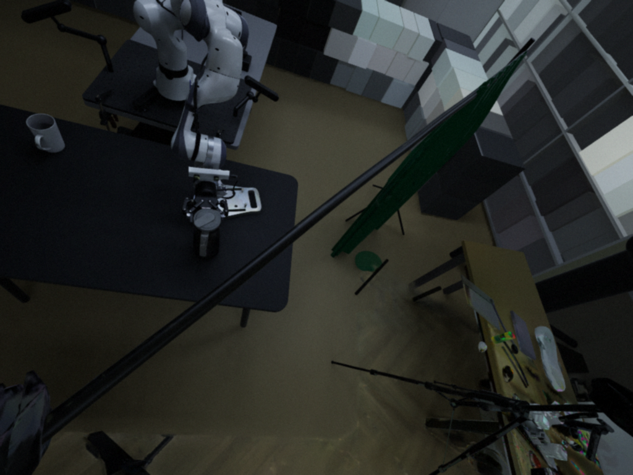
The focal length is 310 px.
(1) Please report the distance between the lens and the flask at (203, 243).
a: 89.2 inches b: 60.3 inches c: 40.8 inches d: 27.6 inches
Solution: c: 40.8 inches
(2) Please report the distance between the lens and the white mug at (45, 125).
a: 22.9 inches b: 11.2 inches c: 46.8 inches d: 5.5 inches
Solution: c: 46.8 inches
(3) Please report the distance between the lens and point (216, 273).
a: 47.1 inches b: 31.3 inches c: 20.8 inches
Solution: a: 47.1 inches
